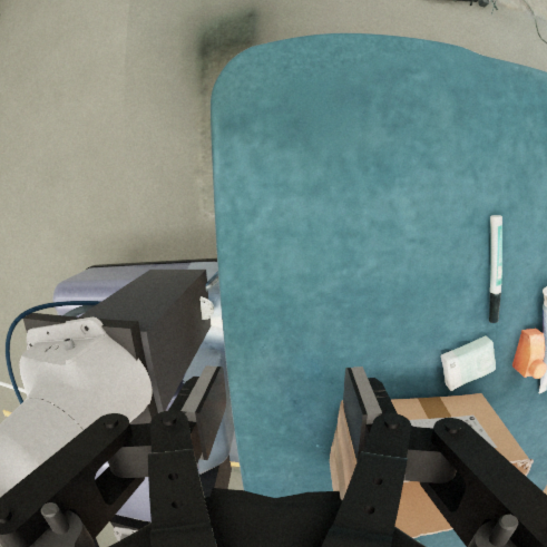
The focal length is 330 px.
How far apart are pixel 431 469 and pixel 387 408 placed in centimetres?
2.9

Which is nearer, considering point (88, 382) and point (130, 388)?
point (88, 382)

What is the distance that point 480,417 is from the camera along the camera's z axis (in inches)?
14.58

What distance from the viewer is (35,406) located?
26.9 centimetres

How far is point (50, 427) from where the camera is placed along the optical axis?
0.840 feet

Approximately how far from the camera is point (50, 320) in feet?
1.356

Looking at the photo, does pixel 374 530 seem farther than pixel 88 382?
No

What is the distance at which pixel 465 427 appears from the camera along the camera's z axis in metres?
0.083

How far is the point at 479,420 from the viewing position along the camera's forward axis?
0.364 m

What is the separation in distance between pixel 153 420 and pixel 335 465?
40.9cm

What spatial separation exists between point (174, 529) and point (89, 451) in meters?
0.042

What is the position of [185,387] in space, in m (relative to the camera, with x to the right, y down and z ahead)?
(-0.035, 0.045, 0.125)

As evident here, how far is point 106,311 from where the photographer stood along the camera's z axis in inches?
19.53

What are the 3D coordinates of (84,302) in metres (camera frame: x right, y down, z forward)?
(-0.335, 0.054, 0.527)

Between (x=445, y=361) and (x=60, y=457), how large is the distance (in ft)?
1.436

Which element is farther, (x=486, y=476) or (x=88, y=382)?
(x=88, y=382)

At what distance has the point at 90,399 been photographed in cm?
32.1

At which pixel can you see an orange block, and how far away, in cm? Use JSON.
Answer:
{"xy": [527, 361], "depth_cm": 37.3}
